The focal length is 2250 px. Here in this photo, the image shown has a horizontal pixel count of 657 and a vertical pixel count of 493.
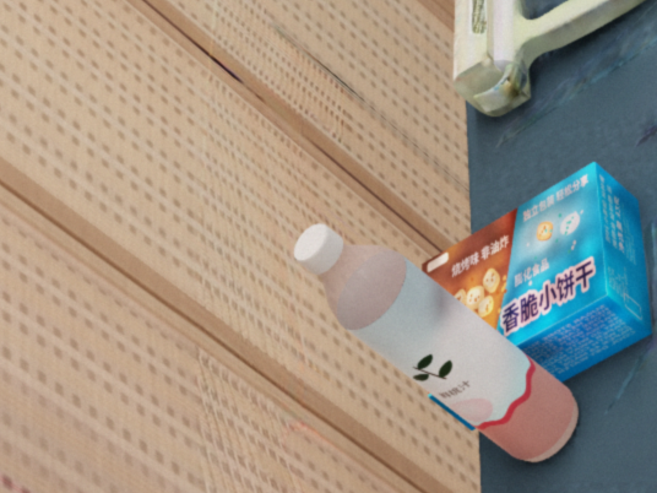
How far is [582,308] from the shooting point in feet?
5.117

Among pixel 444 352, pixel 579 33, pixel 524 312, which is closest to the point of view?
pixel 444 352

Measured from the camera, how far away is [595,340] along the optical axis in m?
1.582

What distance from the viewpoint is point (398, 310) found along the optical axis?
1476mm

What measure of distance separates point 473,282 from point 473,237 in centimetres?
4.6

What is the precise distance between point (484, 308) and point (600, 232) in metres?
0.105

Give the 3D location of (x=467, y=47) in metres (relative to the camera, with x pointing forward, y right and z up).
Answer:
(1.841, 0.113, 0.162)

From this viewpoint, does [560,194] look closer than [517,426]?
No

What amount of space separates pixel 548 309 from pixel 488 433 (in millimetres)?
99

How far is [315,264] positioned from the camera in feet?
4.795

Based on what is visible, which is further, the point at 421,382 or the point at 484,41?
the point at 484,41

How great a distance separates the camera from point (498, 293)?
1.636m

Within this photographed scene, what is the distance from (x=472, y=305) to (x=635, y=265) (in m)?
0.124

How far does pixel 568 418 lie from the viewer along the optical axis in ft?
5.135

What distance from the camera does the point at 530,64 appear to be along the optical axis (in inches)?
72.40

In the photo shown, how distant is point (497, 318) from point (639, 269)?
0.350 feet

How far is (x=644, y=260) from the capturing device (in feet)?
5.328

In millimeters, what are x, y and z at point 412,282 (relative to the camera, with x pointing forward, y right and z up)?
(1483, 55, -24)

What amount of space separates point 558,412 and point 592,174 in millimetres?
186

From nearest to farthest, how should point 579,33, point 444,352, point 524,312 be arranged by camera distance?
point 444,352 < point 524,312 < point 579,33

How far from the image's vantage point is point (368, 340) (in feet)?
4.900

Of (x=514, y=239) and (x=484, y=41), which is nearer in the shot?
(x=514, y=239)

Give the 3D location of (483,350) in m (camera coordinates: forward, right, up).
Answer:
(1.518, 0.104, -0.070)
